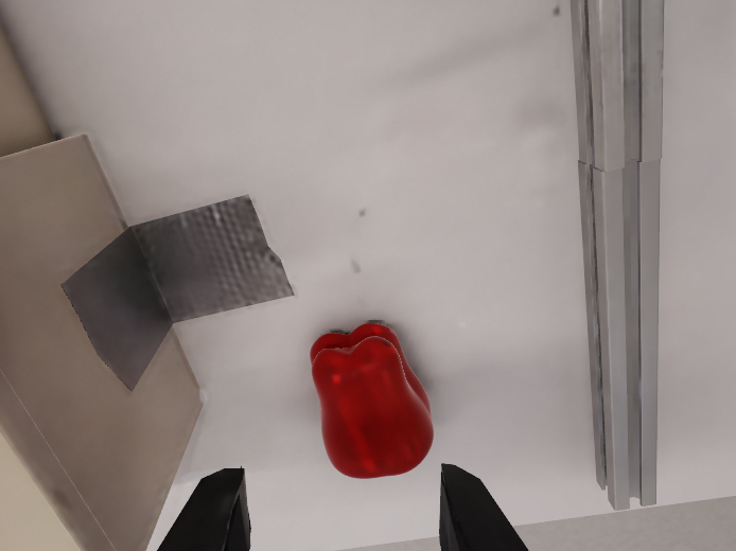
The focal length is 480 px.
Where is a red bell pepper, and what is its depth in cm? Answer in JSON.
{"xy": [358, 406], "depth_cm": 20.0}
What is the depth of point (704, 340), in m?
0.226
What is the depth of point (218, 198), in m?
0.201
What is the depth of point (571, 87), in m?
0.181
